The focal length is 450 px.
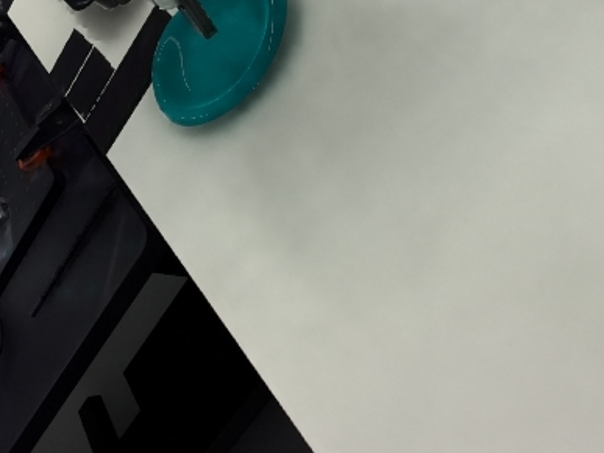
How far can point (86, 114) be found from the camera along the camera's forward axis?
330 mm

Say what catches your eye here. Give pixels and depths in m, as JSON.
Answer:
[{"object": "small teal plate", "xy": [214, 75], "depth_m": 0.253}]

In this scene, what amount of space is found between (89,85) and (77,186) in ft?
0.35

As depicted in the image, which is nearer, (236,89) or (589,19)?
(589,19)

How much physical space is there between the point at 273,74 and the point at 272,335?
0.13m

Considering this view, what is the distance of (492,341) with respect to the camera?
0.509 ft

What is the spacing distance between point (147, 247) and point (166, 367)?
845 millimetres

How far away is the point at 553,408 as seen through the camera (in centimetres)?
14.4

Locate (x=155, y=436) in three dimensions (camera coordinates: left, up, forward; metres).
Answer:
(0.349, -0.491, 1.059)

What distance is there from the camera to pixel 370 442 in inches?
6.71

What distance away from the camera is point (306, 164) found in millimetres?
208

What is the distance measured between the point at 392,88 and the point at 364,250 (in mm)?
70

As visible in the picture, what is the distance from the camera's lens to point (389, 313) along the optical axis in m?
0.17

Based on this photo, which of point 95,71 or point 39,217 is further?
point 39,217

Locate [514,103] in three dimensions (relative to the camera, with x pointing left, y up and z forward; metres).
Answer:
(-0.075, 0.044, 0.164)

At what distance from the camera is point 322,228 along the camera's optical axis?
19.7 centimetres

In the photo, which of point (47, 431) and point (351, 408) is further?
point (47, 431)

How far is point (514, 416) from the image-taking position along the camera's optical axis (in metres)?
0.15
